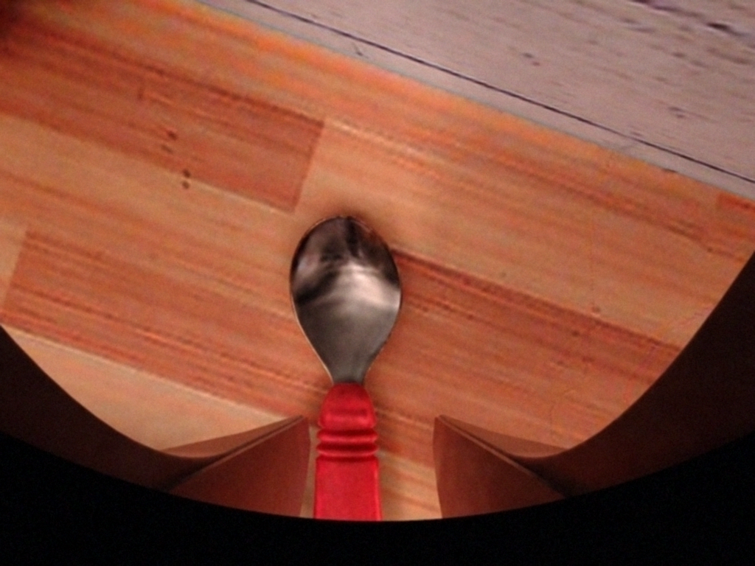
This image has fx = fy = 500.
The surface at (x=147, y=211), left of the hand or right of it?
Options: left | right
left
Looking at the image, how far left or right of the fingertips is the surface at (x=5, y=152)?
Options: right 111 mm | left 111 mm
left 111 mm
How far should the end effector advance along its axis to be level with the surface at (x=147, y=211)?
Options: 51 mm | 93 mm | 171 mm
51 mm
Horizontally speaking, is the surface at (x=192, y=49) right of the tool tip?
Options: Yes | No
No
